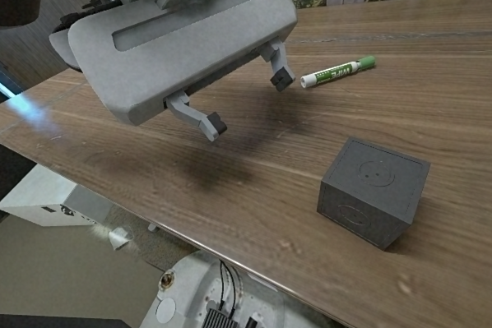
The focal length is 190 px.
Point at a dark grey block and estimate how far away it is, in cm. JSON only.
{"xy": [390, 182], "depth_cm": 13.1}
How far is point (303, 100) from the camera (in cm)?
29.7
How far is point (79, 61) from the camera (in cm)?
12.7
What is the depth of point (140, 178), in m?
0.250
